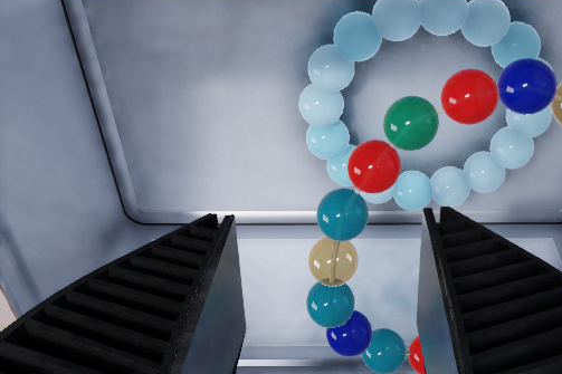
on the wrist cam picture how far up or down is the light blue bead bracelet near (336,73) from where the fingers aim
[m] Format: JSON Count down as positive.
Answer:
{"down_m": -0.019}
